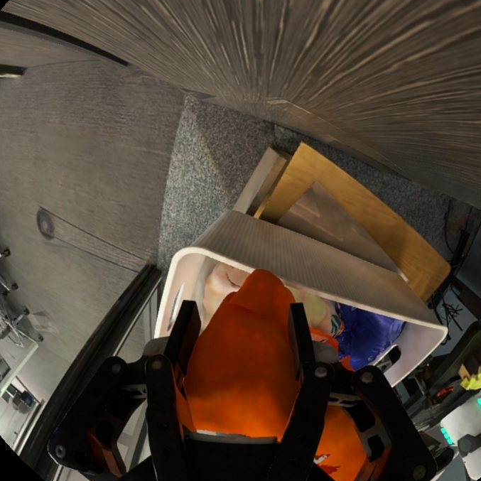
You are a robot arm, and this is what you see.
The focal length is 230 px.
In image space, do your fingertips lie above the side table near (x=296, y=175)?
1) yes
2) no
2
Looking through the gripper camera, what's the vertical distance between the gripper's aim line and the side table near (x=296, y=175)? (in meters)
0.015 m up
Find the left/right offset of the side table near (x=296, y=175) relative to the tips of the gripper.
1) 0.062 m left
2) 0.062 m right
2
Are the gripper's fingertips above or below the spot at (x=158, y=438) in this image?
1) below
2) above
2
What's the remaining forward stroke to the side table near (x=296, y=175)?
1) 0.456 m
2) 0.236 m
2
